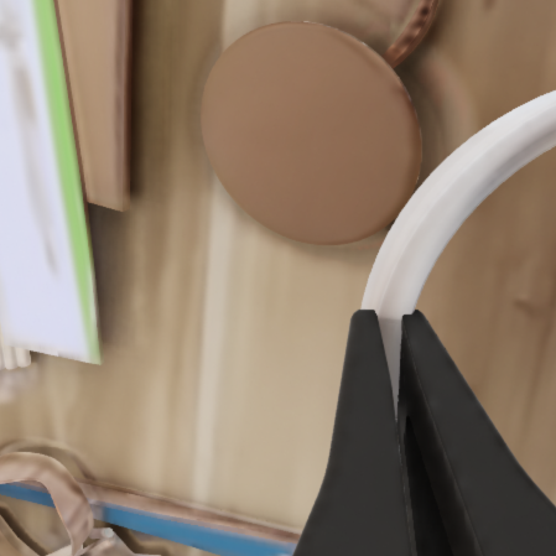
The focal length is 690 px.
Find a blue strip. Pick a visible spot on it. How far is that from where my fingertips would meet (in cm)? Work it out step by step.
Where the fingertips would meet: pixel (383, 332), depth ≈ 10.8 cm
Blue strip: pixel (172, 524), depth ≈ 28.2 cm
Forward = object depth − fingertip depth = 28.2 − 10.8 = 17.4 cm
Right of the fingertips ≈ -6.3 cm
Down from the fingertips ≈ 10.7 cm
Distance = √(forward² + right² + down²) = √(17.4² + (-6.3)² + 10.7²) = 21.4 cm
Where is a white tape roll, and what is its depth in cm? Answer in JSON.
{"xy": [448, 190], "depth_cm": 9.5}
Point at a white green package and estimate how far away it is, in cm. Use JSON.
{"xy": [30, 124], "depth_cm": 23.7}
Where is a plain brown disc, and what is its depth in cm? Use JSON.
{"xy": [330, 177], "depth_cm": 22.2}
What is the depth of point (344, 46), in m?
0.201
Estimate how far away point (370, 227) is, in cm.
22.5
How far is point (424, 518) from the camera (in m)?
0.094
